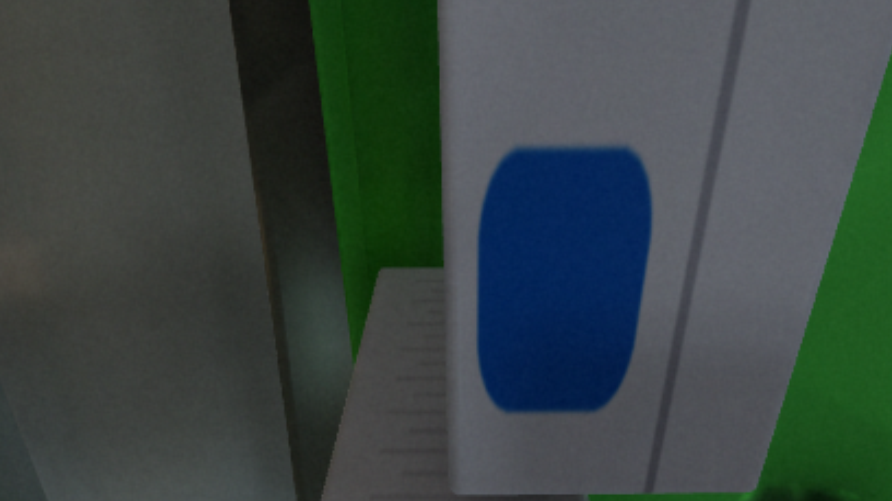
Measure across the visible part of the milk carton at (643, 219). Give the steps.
Real span ≈ 3.9 cm
Opposite edges: (442, 219), (839, 219)
Span in the image = 839 − 442 = 397 px
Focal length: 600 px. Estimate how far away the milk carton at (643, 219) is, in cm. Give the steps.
Depth = focal length × real span / span in the image = 600 × 3.9 / 397 = 5.9 cm
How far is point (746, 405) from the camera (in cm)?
7.1
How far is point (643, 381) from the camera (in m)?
0.069
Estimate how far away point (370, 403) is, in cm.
10.8
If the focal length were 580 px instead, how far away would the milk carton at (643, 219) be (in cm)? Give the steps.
Depth = focal length × real span / span in the image = 580 × 3.9 / 397 = 5.7 cm
